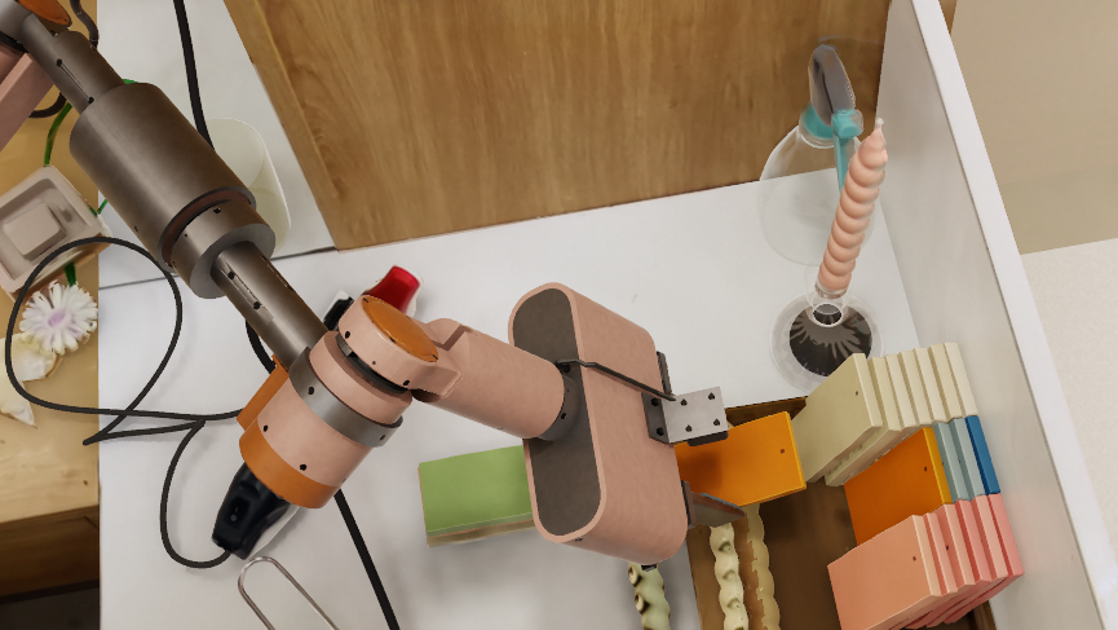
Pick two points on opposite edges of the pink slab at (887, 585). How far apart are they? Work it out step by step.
True size ≈ 5.2 cm
Endpoints: (866, 542), (904, 617)
Apparent size = √((904 - 866)² + (617 - 542)²) = 84 px
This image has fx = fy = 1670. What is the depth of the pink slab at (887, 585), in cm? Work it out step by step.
Depth = focal length × true size / apparent size = 1670 × 5.2 / 84 = 103.4 cm
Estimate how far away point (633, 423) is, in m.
0.92
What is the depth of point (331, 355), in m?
0.79
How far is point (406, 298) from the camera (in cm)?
116.7
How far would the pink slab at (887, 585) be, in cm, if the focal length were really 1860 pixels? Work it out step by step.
Depth = focal length × true size / apparent size = 1860 × 5.2 / 84 = 115.1 cm
